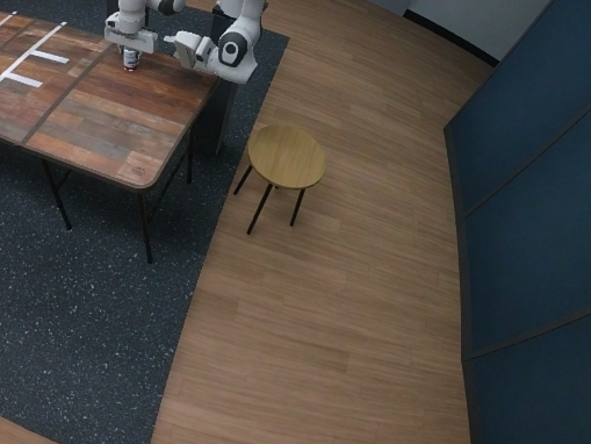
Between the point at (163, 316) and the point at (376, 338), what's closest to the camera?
The point at (163, 316)
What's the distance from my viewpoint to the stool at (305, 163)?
About 5.1 ft
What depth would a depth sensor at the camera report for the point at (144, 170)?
About 3.3 ft
